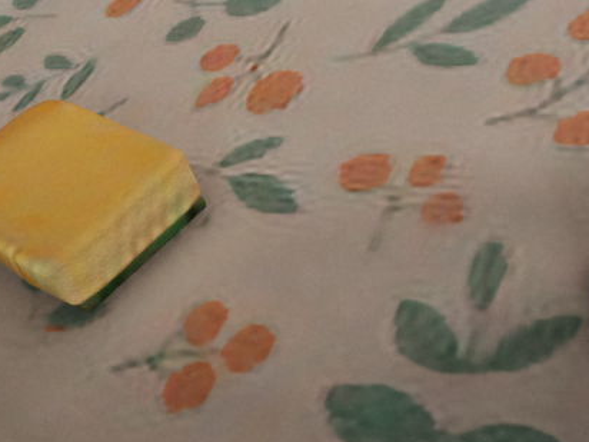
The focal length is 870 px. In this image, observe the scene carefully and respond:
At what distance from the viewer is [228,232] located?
1.079 feet

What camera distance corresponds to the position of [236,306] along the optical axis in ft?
0.98

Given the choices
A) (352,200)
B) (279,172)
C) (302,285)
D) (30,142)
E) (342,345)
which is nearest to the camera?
(342,345)

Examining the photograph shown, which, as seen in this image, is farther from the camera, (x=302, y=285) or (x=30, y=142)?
(x=30, y=142)

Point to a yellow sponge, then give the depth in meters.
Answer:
[50, 199], 0.331 meters

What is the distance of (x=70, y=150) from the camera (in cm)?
35.1

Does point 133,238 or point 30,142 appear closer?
point 133,238

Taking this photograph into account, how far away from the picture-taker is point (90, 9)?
0.51m

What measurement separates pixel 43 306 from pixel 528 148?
0.19 metres

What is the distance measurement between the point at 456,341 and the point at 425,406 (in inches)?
0.94

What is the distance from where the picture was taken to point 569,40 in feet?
1.12

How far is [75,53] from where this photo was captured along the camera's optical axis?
47.8 cm

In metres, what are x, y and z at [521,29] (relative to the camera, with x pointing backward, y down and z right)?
(-0.358, -0.078, 0.093)

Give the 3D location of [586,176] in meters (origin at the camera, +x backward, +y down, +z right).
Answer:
(-0.288, -0.015, 0.097)

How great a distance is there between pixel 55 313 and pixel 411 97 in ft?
0.53

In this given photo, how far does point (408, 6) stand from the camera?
15.70 inches

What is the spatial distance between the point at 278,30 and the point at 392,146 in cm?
11.9

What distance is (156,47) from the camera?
452mm
